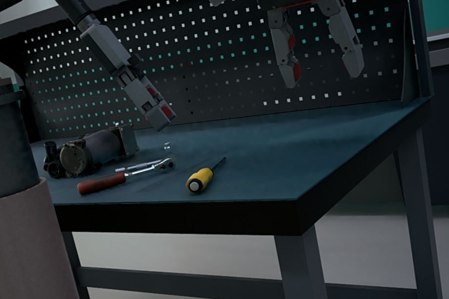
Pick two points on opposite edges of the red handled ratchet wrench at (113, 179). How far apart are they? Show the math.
Physical size: about 20.2 cm
Endpoints: (78, 190), (175, 162)
Size in the image = sqrt((175 - 78)^2 + (190 - 162)^2) = 101 px
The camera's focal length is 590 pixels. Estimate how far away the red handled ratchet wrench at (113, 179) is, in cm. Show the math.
Depth = focal length * physical size / size in the image = 590 * 20.2 / 101 = 118.0 cm
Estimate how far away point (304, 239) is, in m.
0.92
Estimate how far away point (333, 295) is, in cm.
173.1
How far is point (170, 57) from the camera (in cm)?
181.6
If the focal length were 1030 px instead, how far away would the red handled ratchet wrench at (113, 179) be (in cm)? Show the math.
Depth = focal length * physical size / size in the image = 1030 * 20.2 / 101 = 206.0 cm
